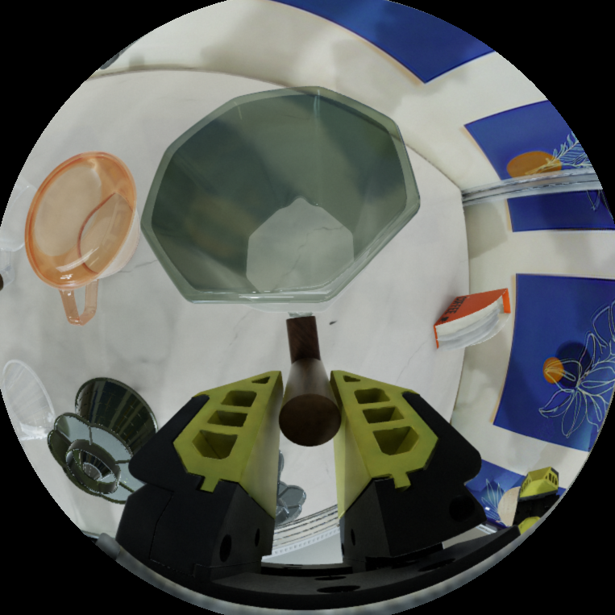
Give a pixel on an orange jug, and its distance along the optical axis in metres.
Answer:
[79, 220], 0.073 metres

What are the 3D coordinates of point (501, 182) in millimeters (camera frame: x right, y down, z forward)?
(511, -329, 346)

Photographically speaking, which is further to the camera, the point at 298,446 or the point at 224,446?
the point at 298,446

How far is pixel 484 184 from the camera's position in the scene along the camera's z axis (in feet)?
1.29

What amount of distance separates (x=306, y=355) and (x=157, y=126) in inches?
11.39

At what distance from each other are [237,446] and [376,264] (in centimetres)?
29.2

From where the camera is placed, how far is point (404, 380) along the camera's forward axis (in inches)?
13.46

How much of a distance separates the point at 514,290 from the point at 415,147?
0.43 m

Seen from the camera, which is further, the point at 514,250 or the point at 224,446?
the point at 514,250

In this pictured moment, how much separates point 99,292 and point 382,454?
245 mm

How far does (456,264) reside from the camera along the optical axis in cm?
42.0

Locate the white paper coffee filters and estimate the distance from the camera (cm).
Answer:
(460,342), 33.5 cm

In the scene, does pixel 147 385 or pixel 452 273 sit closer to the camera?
pixel 147 385

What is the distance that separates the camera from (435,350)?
1.270ft

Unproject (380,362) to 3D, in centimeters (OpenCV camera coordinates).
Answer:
(11.0, 8.2, 30.9)

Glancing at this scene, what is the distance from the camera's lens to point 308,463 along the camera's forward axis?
26.2 cm

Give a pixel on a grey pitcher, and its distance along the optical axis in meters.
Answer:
(293,196), 0.051 meters

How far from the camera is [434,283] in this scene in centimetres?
37.1

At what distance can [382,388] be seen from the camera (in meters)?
0.07

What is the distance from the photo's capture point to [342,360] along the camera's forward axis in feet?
0.90
